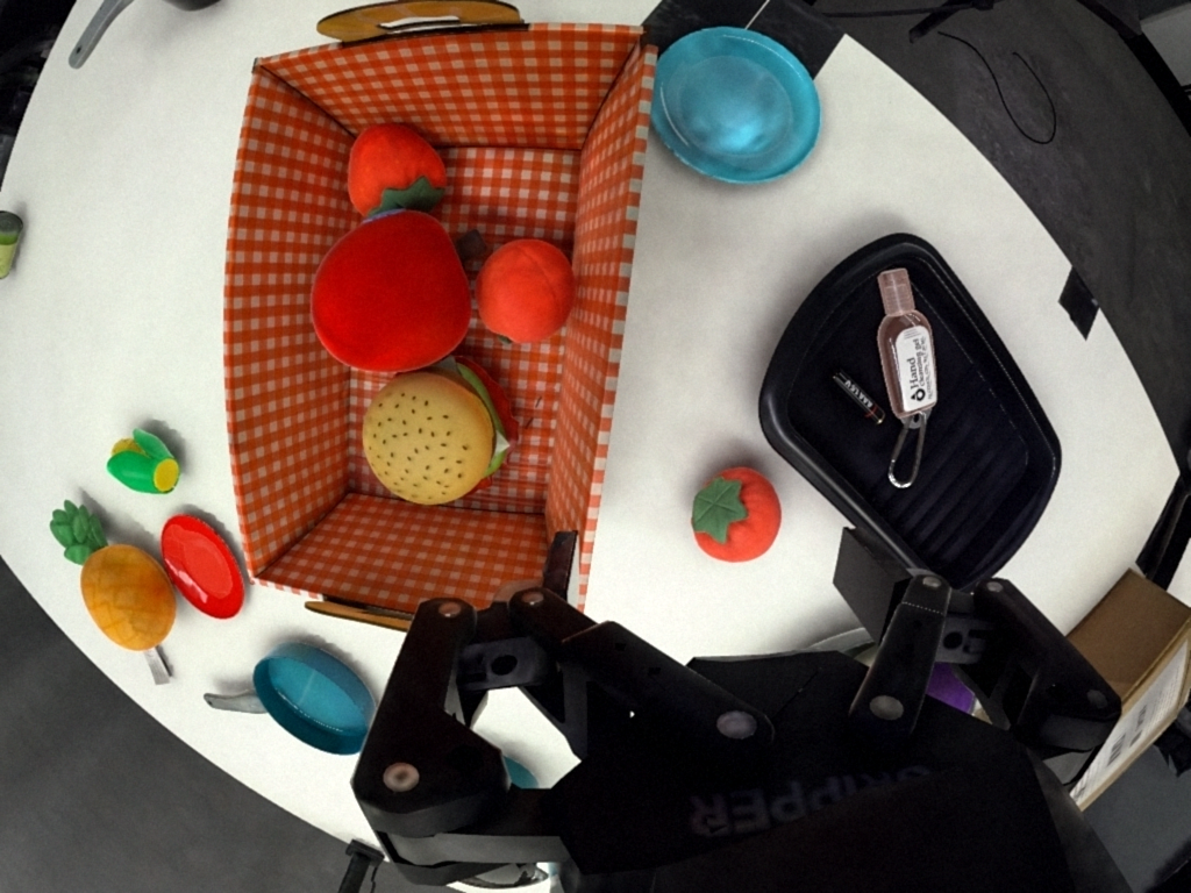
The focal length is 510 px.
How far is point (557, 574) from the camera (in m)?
0.126
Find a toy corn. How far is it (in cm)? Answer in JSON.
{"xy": [143, 461], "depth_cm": 27.3}
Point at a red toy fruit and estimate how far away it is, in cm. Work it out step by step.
Pixel: (748, 520)
Edges: (736, 468), (736, 562)
Apparent size = 562 - 468 = 94 px
Actual size ≈ 5.2 cm
Distance from the camera = focal length * actual size / apparent size = 510 * 5.2 / 94 = 28.2 cm
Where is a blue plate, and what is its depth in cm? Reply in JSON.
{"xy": [765, 104], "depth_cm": 23.7}
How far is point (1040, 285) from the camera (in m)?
0.258
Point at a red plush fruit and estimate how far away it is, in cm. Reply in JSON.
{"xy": [377, 169], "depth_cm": 20.2}
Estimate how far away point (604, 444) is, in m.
0.196
